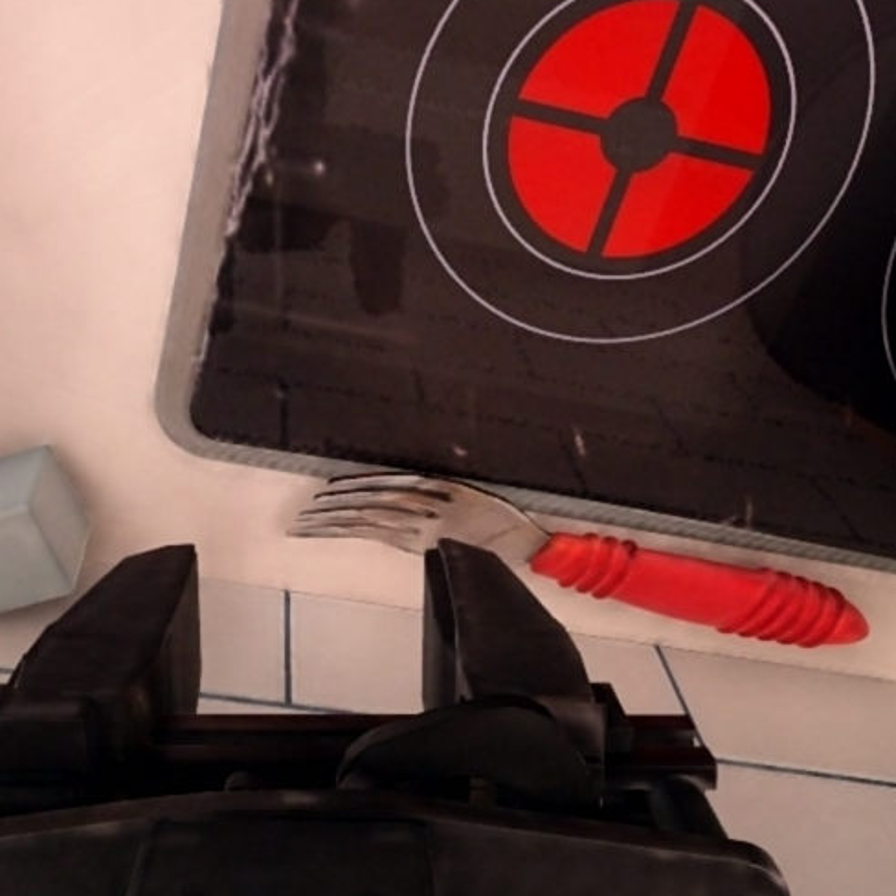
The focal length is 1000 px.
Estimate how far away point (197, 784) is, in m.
0.118
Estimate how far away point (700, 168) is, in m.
0.198
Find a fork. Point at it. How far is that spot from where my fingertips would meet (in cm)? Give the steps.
Where the fingertips would meet: pixel (308, 602), depth ≈ 16.4 cm
Fork: pixel (683, 593), depth ≈ 23.9 cm
Ahead = object depth - fingertip depth = 23.9 - 16.4 = 7.5 cm
Right of the fingertips ≈ 8.7 cm
Down from the fingertips ≈ 1.8 cm
Straight-line distance = √(ahead² + right² + down²) = √(7.5² + 8.7² + 1.8²) = 11.6 cm
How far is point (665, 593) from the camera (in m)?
0.239
